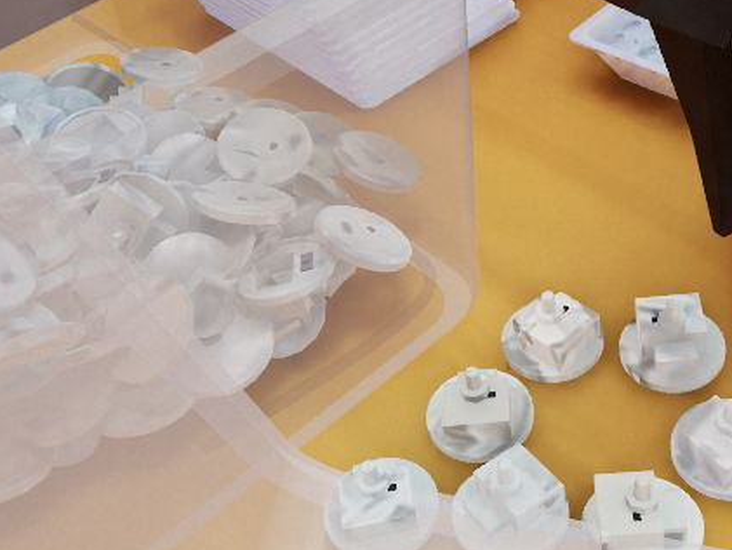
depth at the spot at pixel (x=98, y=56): 19.9 inches.
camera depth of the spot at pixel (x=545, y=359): 12.3 inches.
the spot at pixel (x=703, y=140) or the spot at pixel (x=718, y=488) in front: The spot at pixel (x=703, y=140).
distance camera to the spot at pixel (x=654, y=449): 11.4 inches.
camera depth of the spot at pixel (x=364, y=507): 11.0 inches.
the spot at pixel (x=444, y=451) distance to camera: 11.9 inches.
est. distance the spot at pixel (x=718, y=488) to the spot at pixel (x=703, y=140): 3.9 inches.
